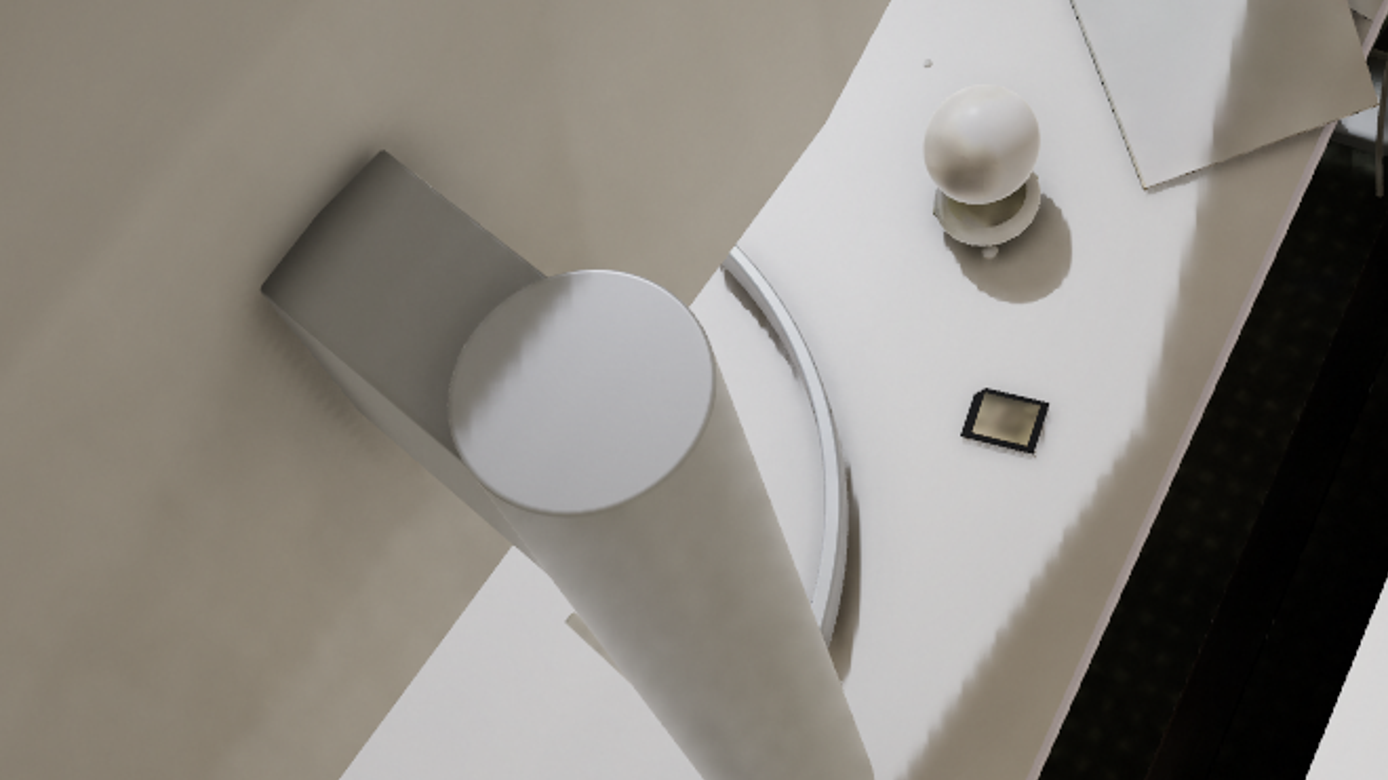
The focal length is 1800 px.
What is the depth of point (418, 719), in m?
0.77
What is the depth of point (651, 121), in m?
0.47
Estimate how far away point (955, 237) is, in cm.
78.7
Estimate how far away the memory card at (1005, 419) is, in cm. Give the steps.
Real size: about 3.2 cm
Endpoints: (968, 411), (1042, 428)
Apparent size = sqrt((1042 - 968)^2 + (428 - 411)^2) = 76 px
Distance from the camera = focal length * real size / apparent size = 1800 * 3.2 / 76 = 75.8 cm
